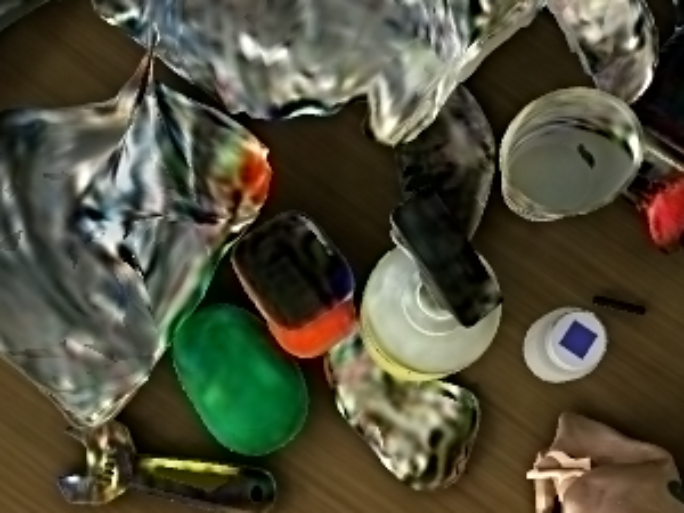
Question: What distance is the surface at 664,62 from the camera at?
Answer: 77.9 centimetres

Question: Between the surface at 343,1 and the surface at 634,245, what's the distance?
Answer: 22.6 centimetres

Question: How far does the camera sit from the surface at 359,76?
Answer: 76.4 centimetres

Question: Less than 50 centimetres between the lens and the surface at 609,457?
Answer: No

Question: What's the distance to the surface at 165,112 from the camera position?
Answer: 75.1 centimetres

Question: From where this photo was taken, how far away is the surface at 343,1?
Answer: 71.0 centimetres

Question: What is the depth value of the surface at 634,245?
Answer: 78.7 centimetres

